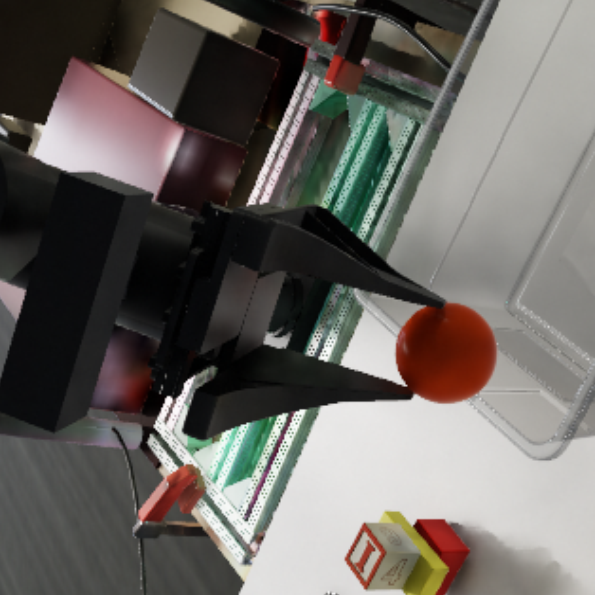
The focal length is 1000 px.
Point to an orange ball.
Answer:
[440,357]

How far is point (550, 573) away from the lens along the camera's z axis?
1.965ft

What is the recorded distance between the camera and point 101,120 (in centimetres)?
135.0

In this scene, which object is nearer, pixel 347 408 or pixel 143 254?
pixel 143 254

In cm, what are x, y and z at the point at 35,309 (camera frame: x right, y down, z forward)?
(-9.2, 0.4, 36.8)

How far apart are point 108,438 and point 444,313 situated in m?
0.843

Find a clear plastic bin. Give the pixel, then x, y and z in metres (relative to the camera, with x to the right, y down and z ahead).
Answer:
(535, 190), at (0.155, -0.070, 0.636)

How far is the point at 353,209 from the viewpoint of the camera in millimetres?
1001

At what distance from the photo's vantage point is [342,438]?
784 mm

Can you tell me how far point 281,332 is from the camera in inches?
39.09

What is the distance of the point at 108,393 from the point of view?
4.096 ft

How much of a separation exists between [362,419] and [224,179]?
20.36 inches

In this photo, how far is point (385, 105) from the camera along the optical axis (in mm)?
973

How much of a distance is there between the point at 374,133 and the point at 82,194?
2.135 feet

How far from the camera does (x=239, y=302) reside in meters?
0.434

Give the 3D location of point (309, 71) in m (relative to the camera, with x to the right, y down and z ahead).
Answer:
(0.014, -0.249, 1.089)

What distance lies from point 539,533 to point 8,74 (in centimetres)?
119.6
